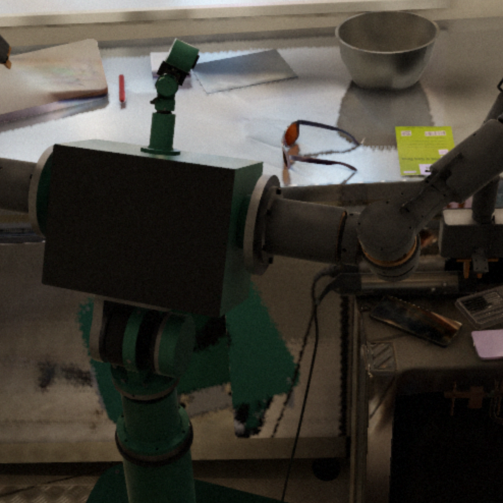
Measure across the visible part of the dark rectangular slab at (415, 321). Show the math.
True size ≈ 16.6 cm
Edges: (376, 305), (455, 337)
Size in pixels = √((455 - 376)² + (337 - 305)²) = 85 px
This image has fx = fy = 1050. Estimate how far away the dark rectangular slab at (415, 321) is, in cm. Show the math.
Distance from the camera = focal length · true size / size in pixels = 1050 · 16.6 / 85 = 205.1 cm
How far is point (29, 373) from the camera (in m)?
2.387
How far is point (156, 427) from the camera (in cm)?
187.6
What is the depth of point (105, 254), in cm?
173.9
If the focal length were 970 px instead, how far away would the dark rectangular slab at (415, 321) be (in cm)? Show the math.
Distance from the camera = focal length · true size / size in pixels = 970 · 16.6 / 85 = 189.4 cm
